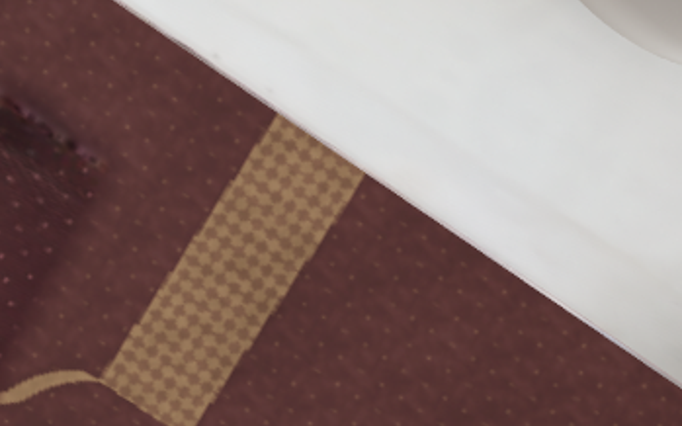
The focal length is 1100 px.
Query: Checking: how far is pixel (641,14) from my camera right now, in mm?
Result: About 311 millimeters from the camera.
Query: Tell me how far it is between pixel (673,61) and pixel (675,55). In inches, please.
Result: About 0.7 inches, straight-line.
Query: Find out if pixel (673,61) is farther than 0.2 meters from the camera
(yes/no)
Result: Yes.
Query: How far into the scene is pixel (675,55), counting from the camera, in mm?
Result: 342 millimeters.
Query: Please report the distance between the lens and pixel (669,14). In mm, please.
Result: Approximately 289 millimeters.
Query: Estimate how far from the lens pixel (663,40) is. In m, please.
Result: Close to 0.324 meters.
